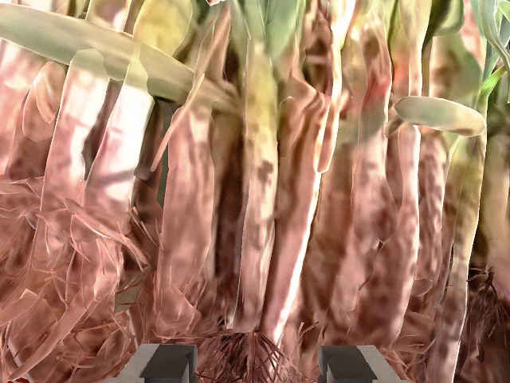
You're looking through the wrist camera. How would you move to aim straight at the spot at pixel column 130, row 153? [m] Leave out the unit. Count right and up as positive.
(-0.086, 0.073)
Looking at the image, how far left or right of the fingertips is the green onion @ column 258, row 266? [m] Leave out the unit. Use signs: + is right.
0.001
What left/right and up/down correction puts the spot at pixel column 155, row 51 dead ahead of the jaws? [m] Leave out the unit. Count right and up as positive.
(-0.071, 0.146)
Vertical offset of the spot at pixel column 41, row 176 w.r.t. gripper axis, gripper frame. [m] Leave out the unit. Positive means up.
0.058
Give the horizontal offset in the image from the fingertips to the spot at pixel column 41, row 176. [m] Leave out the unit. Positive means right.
-0.143
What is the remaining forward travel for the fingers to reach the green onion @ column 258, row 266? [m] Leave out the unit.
0.115
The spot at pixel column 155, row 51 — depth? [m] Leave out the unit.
0.212
